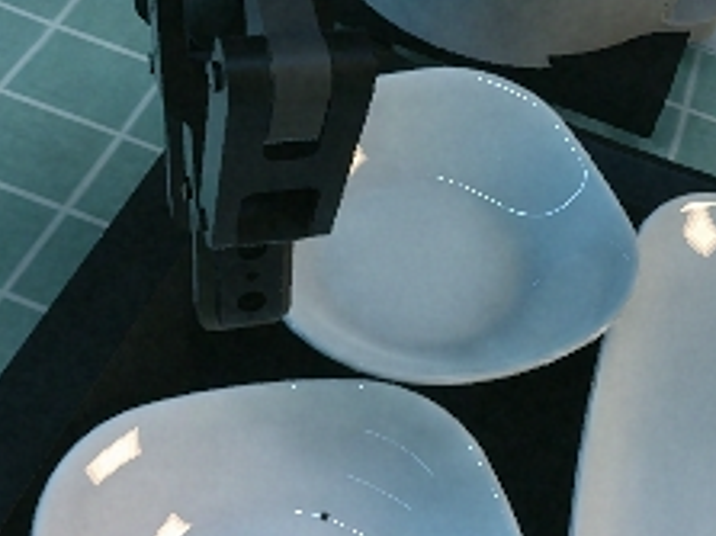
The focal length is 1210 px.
camera depth of pixel (x=467, y=30)	455 mm
pixel (x=441, y=113) depth value	428 mm
farther target (pixel (x=113, y=101), pixel (x=390, y=438))	pixel (x=113, y=101)
range to pixel (x=393, y=322)	390 mm
sensor-to-pixel (x=338, y=4) distance	482 mm
pixel (x=40, y=447) distance from viewpoint	323 mm
